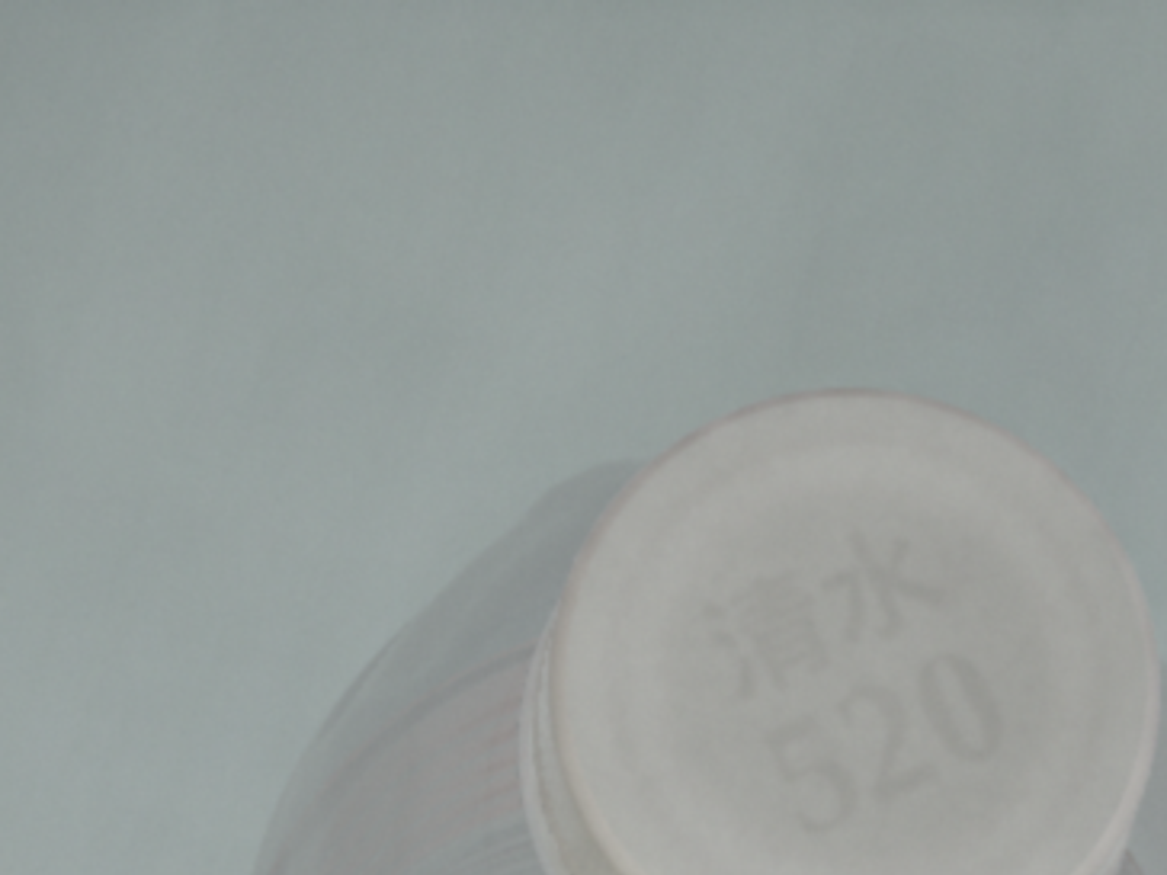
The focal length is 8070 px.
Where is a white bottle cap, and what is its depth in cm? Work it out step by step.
Pixel: (831, 642)
Opposite edges: (552, 623), (1134, 817)
Apparent span = sqrt((1134 - 552)^2 + (817 - 623)^2) = 613 px
Actual span ≈ 3.1 cm
Distance = focal length * actual span / apparent span = 8070 * 3.1 / 613 = 40.8 cm
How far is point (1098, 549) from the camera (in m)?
0.414
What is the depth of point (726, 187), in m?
0.653
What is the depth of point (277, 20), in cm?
65.4
